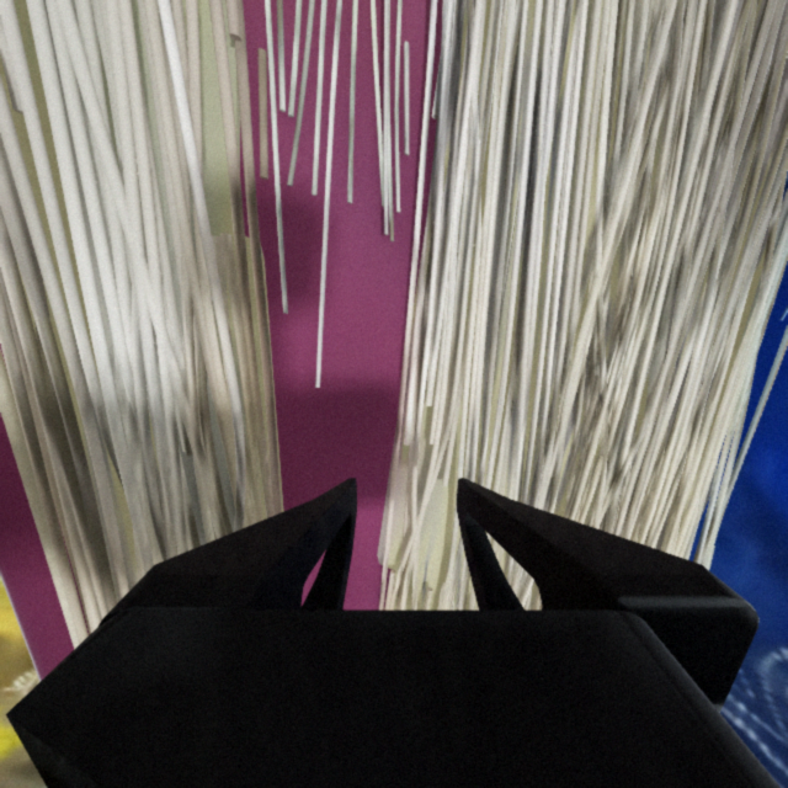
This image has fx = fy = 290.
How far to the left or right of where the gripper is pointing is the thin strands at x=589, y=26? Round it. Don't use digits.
Seven centimetres right
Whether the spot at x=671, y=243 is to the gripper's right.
Yes
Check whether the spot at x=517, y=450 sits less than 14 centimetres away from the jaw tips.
Yes
